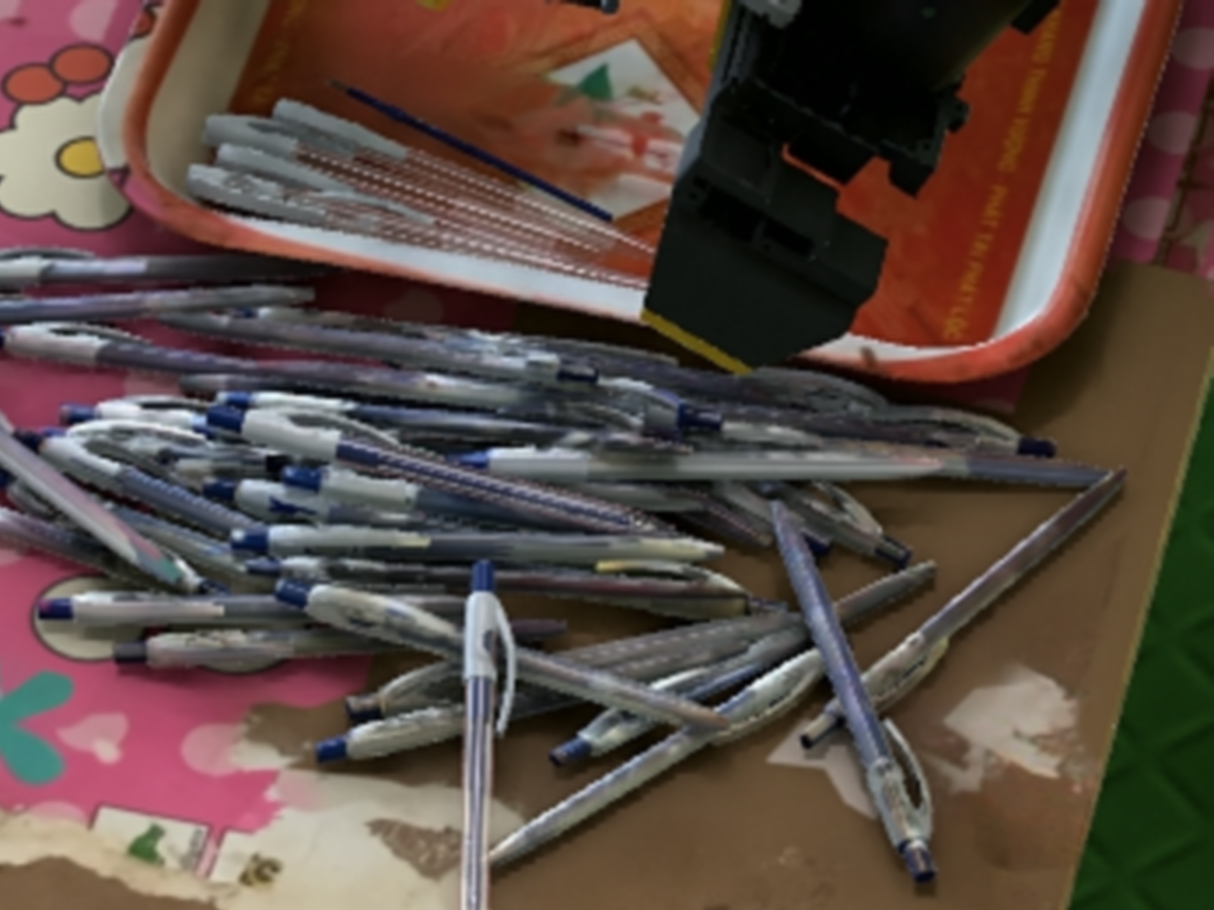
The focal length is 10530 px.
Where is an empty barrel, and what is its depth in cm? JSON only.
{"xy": [278, 138], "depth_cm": 335.2}
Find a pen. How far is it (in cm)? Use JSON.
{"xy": [697, 418], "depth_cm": 324.9}
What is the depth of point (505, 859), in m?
3.164
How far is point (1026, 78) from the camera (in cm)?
337.9
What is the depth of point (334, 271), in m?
3.327
